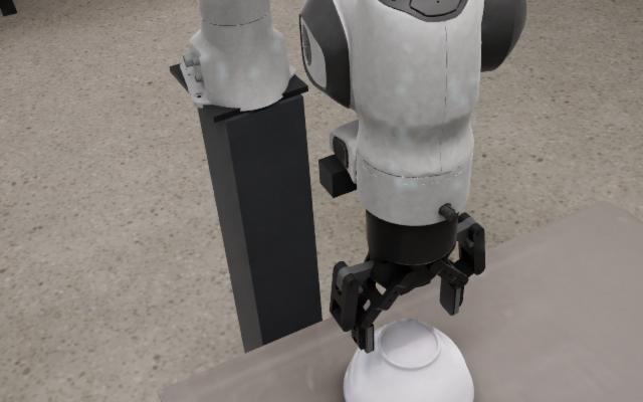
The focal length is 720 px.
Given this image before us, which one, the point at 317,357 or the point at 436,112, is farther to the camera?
the point at 317,357

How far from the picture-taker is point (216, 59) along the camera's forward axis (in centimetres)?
112.6

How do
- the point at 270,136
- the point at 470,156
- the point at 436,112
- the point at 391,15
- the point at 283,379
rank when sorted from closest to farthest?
the point at 391,15, the point at 436,112, the point at 470,156, the point at 283,379, the point at 270,136

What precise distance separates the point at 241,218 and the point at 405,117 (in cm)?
81.8

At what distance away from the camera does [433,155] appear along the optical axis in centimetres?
50.5

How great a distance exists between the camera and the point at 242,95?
3.774ft

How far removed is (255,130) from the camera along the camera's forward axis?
3.885 ft

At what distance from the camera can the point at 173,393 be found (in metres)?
0.74

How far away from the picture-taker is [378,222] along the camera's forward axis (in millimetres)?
565

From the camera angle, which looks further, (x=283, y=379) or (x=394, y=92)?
(x=283, y=379)

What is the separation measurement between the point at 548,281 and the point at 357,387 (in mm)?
279

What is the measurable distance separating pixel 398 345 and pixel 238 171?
1.946ft

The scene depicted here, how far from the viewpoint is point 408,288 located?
0.63m

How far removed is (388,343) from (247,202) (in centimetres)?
61.2

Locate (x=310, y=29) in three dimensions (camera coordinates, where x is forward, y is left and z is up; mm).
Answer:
(535, 8, 127)

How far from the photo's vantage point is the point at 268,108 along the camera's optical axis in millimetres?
1174

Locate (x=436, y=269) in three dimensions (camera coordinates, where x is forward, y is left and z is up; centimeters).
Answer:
(61.5, -9.8, -5.8)

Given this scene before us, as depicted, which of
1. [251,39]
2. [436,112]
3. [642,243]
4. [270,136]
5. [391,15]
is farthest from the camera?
[270,136]

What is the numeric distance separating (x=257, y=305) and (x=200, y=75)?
0.47 metres

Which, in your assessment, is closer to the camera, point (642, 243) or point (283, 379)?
point (283, 379)

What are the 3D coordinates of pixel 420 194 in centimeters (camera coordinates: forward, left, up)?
(52.2, -7.1, 0.5)

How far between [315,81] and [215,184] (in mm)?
817

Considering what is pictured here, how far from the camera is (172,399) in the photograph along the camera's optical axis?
0.74 m
